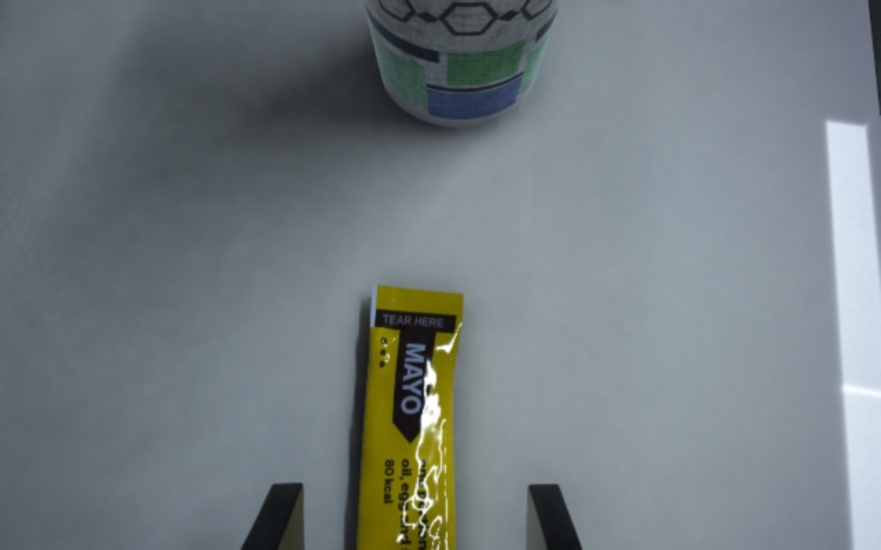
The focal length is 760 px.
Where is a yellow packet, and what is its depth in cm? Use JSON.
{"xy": [427, 333], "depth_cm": 24.0}
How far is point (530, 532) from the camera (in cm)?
16.8
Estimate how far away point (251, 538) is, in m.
0.150
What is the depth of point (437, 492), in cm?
21.7
